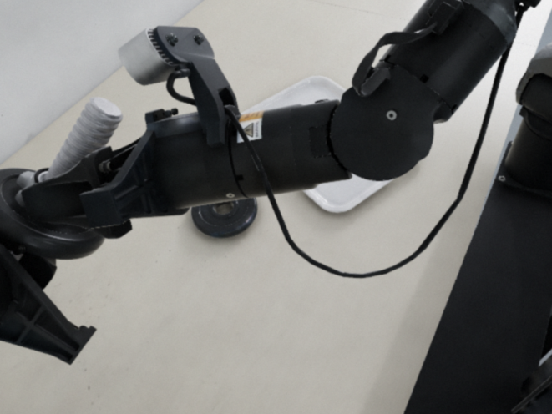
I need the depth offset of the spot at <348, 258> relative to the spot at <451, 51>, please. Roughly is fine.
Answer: 13in
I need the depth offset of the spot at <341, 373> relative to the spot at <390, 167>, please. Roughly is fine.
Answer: 9in
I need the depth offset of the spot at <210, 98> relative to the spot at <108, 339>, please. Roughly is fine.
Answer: -10in
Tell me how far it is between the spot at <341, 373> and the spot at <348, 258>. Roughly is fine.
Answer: 6in
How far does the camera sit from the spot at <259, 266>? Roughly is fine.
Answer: 23in
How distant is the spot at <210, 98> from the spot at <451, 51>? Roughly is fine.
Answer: 6in
